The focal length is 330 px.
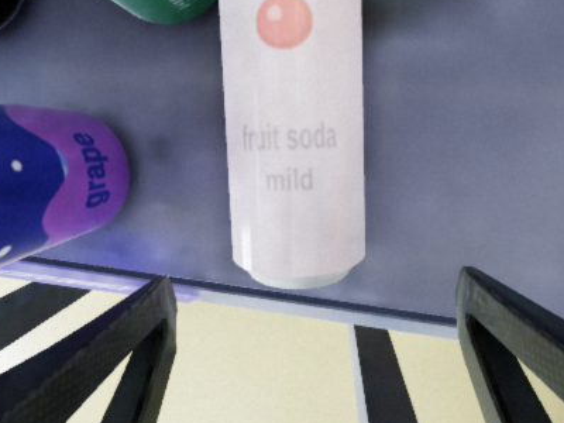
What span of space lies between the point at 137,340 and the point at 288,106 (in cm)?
8.0

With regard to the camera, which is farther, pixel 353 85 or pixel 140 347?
pixel 353 85

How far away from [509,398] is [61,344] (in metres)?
0.098

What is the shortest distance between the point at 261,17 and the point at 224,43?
2.0 cm

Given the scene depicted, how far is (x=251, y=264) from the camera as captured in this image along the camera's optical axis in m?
0.130

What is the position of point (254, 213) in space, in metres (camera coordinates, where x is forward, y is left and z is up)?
(0.124, 0.009, 0.001)

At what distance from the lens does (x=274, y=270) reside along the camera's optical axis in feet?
0.411

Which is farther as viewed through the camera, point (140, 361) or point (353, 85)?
point (353, 85)

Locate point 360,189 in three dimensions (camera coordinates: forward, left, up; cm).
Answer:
(13.0, -3.2, 1.0)

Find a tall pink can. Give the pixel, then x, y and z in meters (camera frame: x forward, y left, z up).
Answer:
(284, 51), at (0.106, -0.001, 0.055)

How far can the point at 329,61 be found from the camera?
4.29 inches

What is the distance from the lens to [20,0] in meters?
0.165

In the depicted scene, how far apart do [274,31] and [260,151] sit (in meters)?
0.041

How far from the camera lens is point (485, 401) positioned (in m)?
0.085

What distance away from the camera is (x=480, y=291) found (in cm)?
8.3

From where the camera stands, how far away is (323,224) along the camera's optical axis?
0.121 meters

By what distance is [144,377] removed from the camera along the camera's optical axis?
0.093m
